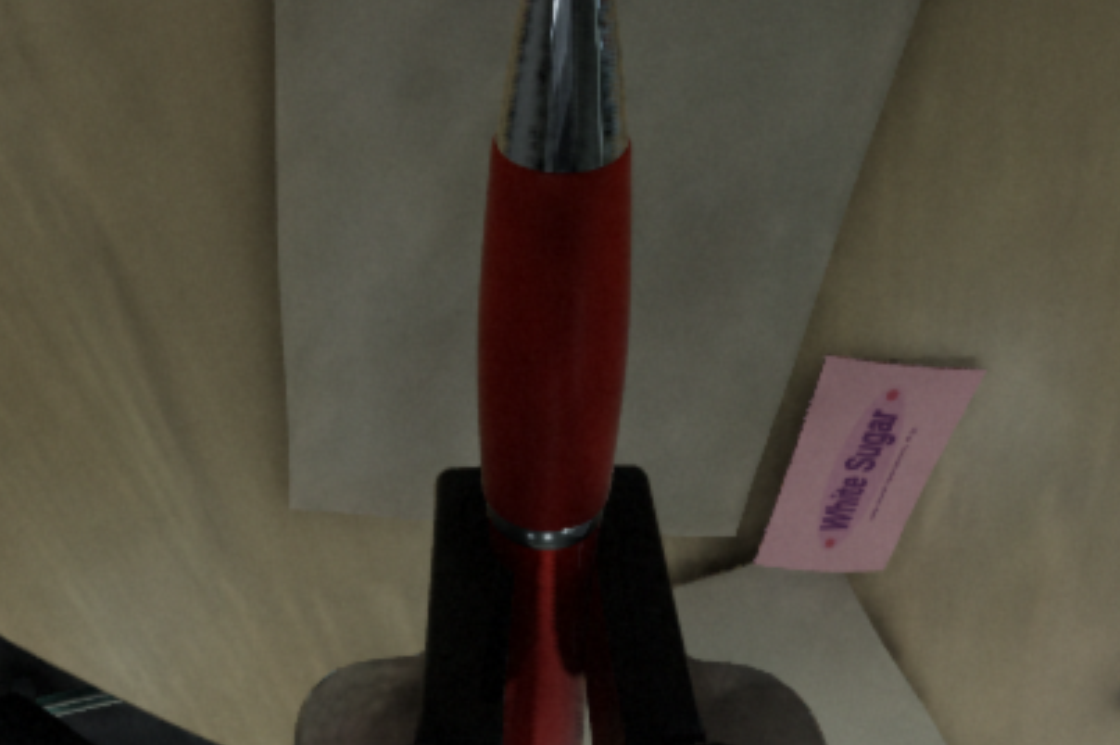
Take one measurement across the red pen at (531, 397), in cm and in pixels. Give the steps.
Actual span ≈ 1.2 cm
Edge pixels: (478, 396), (622, 400)
Apparent span = √((622 − 478)² + (400 − 396)²) = 144 px
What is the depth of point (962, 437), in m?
0.233
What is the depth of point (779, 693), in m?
0.095
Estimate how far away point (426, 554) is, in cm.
25.7
